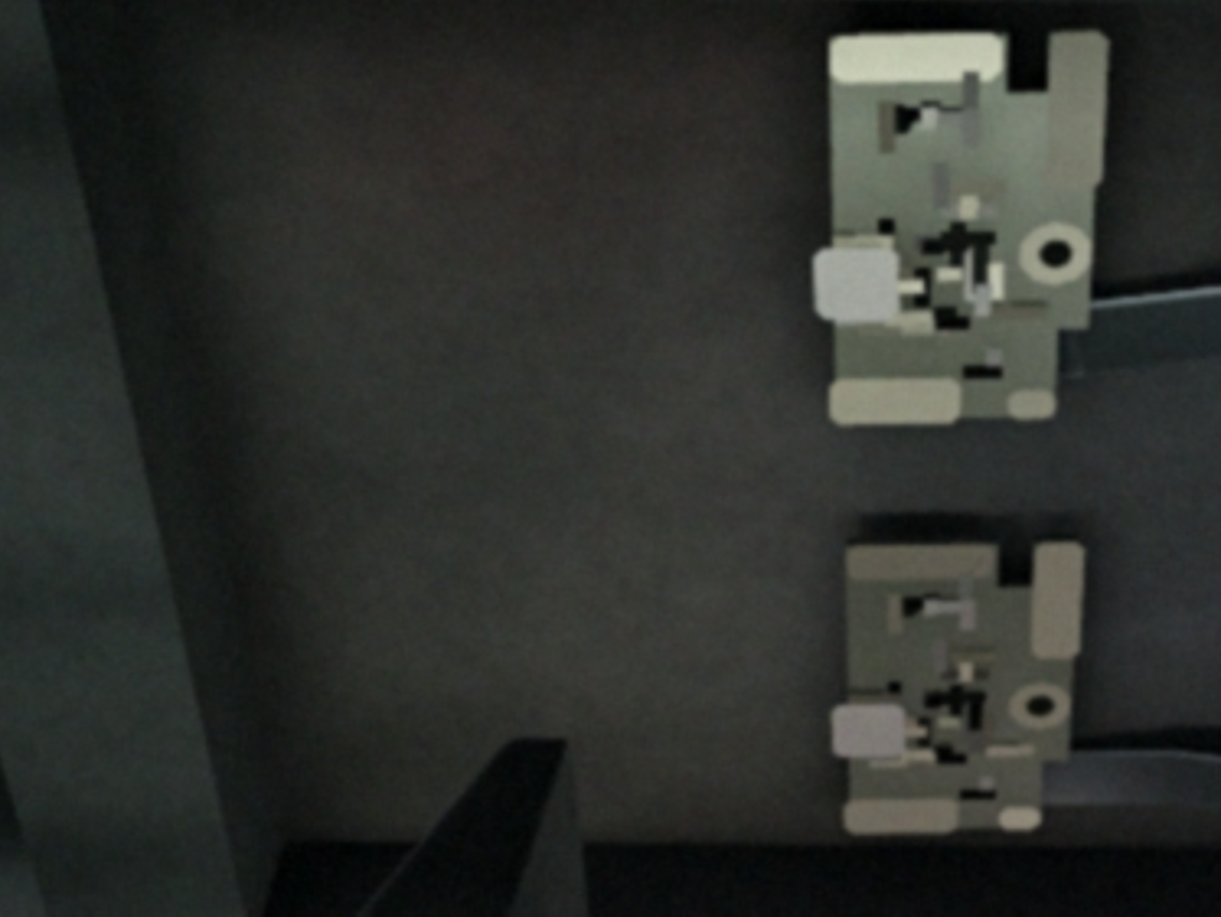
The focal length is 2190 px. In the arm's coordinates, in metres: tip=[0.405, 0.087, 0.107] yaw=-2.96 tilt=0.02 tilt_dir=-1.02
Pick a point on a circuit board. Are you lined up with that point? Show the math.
Circuit board: pixel (964, 262)
Where the gripper would land: (916, 142)
Offset right in the image ≈ 0.003 m
Offset up in the image ≈ -0.010 m
Image right, in the arm's axes = (cos(yaw), sin(yaw)) = (cos(-2.96), sin(-2.96)) = (-0.984, -0.181)
Image up, in the arm's axes = (-sin(yaw), cos(yaw)) = (0.181, -0.984)
Move = offset right × image right + offset up × image up = 0.003 × (-0.984, -0.181) + (-0.010) × (0.181, -0.984) = (-0.005, 0.009) m
Goal = tip + move = (0.405, 0.087) + (-0.005, 0.009) = (0.400, 0.096) m
Length of the move = √((-0.005)² + 0.009²) = 0.010 m
Lined up (within 0.02 m)? 0.010 < 0.02, so yes
